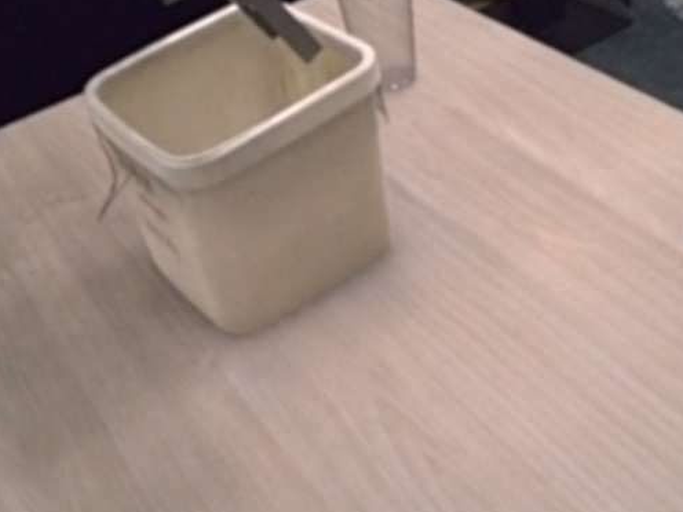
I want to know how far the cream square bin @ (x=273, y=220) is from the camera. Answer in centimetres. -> About 65.1 cm
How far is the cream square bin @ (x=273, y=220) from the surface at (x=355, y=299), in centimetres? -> About 9.0 cm
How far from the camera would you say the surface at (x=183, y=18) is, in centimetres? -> About 196.8 cm
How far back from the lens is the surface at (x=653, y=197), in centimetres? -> About 73.3 cm
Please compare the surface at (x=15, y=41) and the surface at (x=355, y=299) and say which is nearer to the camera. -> The surface at (x=355, y=299)
